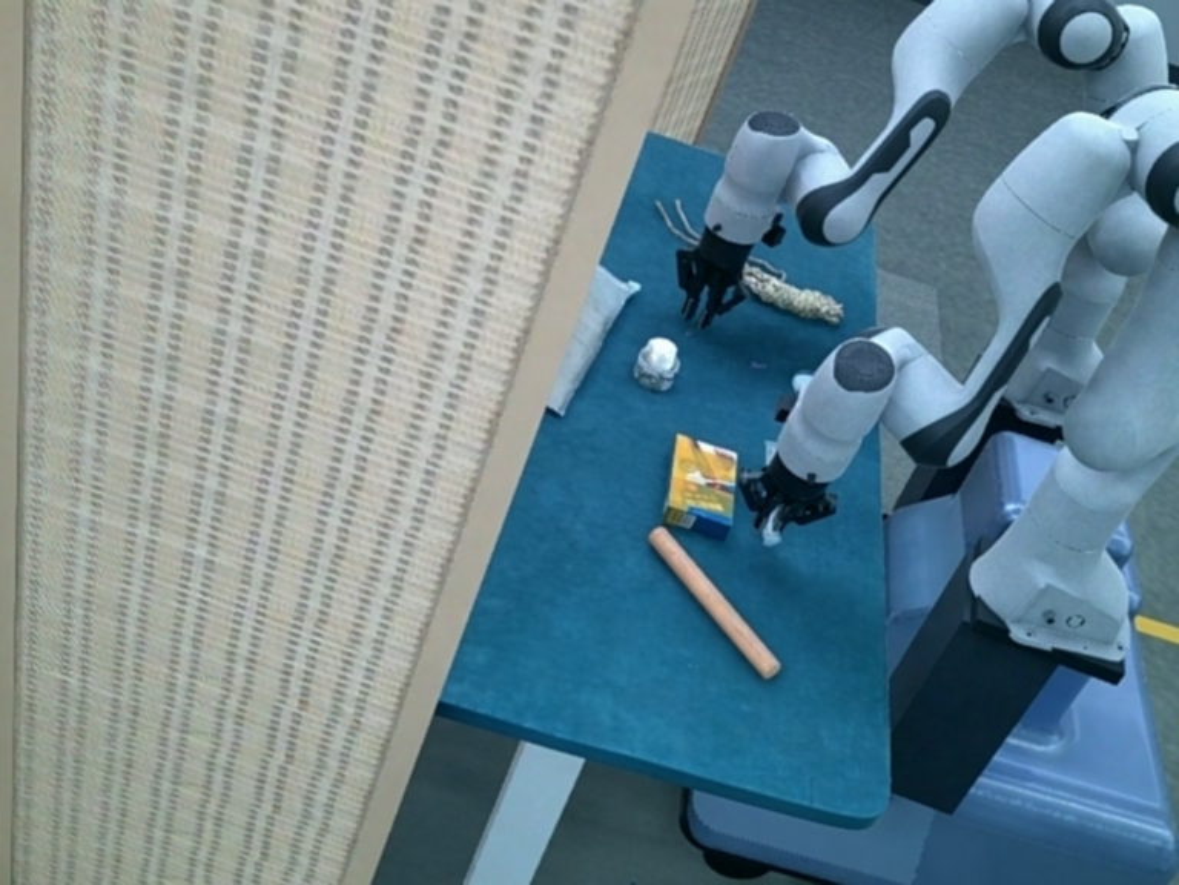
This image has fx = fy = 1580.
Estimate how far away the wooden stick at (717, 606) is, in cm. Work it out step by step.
Real size ~ 24.1 cm
Endpoints: (653, 531), (775, 674)
Apparent size = sqrt((775 - 653)**2 + (674 - 531)**2) = 188 px
Distance = focal length * real size / apparent size = 1580 * 24.1 / 188 = 202.5 cm
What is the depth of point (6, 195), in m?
1.347
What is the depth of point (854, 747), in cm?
183.1
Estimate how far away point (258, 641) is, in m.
1.639
